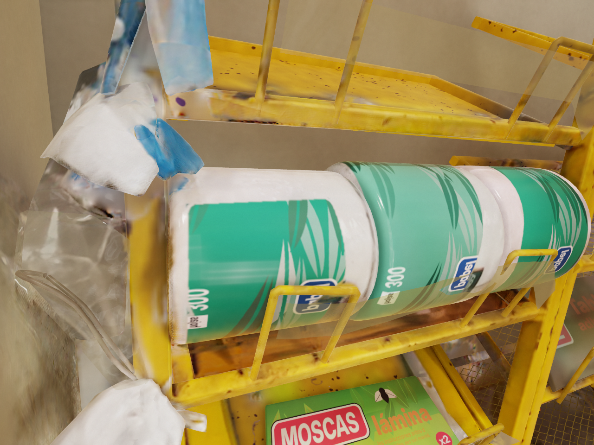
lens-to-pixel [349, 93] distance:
26.8 cm
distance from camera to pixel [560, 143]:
26.9 cm
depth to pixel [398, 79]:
37.6 cm
